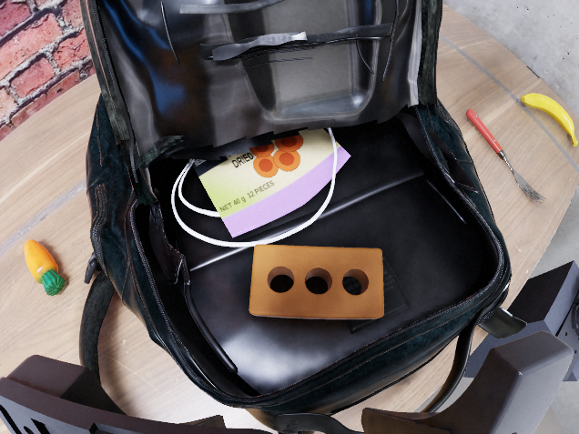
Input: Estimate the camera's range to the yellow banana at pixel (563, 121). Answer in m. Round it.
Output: 0.43 m.
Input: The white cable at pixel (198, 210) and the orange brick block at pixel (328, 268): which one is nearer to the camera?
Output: The orange brick block.
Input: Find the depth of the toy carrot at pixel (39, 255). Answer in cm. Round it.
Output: 27 cm.
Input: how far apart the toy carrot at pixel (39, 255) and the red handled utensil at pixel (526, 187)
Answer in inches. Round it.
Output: 28 in.
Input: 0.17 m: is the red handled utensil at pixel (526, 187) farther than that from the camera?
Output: Yes.
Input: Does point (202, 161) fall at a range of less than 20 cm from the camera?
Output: No.
